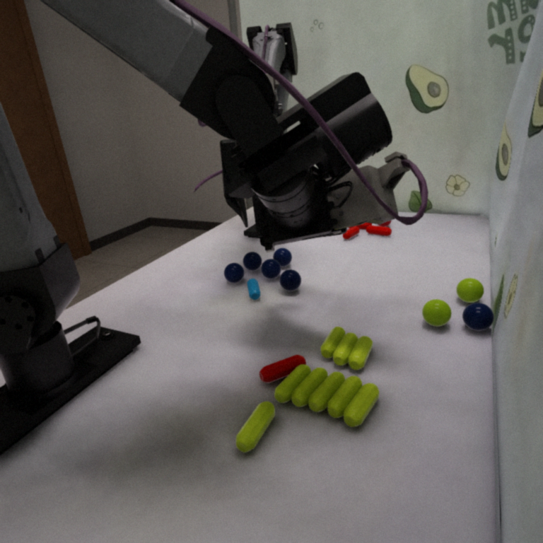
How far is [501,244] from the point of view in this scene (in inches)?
21.54

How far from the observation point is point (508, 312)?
40.3 cm

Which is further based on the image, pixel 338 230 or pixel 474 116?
pixel 474 116

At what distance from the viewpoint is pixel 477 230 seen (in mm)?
802

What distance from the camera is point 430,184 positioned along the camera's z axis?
0.932 metres

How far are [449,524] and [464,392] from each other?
0.143m

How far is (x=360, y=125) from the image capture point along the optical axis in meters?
0.320

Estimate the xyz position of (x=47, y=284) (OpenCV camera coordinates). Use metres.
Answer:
(-0.196, 0.011, 0.339)

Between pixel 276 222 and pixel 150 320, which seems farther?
pixel 150 320

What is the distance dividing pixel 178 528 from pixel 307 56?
3.191 ft

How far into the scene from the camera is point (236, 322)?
1.729 feet

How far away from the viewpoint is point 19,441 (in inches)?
14.08

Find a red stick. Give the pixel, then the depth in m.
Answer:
(278, 368), 0.407 m

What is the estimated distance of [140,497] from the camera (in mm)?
298

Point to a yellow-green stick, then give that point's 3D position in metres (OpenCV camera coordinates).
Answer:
(359, 347), at (0.098, 0.084, 0.428)

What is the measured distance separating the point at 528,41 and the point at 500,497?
28.70 inches

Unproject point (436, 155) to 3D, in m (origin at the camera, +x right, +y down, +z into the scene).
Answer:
(0.384, -0.271, 0.898)

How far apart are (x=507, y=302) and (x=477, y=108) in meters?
0.540

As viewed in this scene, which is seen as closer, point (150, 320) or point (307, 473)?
point (307, 473)
